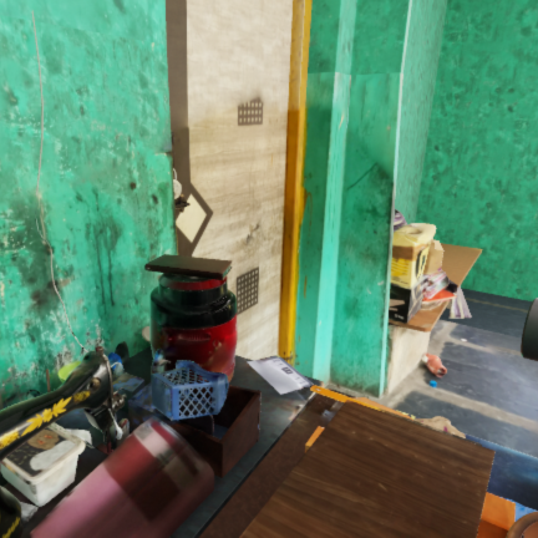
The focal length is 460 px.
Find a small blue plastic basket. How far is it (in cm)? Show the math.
Location: (167, 395)
Opposite edges: (152, 391), (229, 387)
Size in pixels = √((229 - 152)² + (391 - 387)²) = 77 px
Actual size ≈ 13.5 cm
Distance = focal length · actual size / size in pixels = 460 · 13.5 / 77 = 80.6 cm
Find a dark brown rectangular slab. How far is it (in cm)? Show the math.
Location: (214, 272)
Opposite edges: (148, 262), (230, 270)
Size in pixels = √((230 - 148)² + (270 - 262)²) = 82 px
Actual size ≈ 18.3 cm
Distance = focal length · actual size / size in pixels = 460 · 18.3 / 82 = 102.7 cm
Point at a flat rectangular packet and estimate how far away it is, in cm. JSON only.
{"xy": [274, 368], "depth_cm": 112.5}
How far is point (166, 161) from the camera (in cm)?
121.8
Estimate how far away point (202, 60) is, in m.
1.455
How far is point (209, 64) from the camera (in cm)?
148.6
